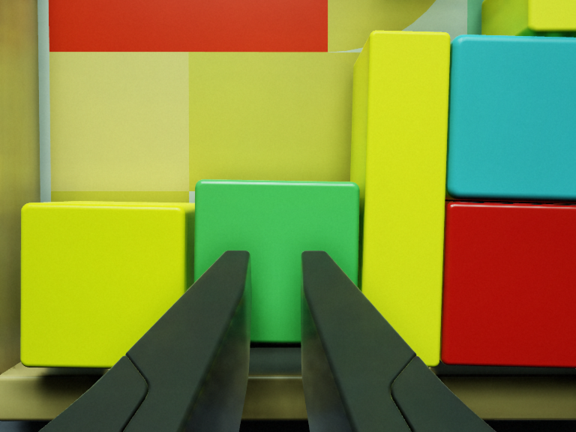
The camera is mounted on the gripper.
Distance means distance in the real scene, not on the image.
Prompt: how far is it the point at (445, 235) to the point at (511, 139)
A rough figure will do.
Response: roughly 2 cm

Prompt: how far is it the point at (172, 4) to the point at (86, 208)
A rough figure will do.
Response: roughly 5 cm

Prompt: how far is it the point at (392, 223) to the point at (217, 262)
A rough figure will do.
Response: roughly 3 cm

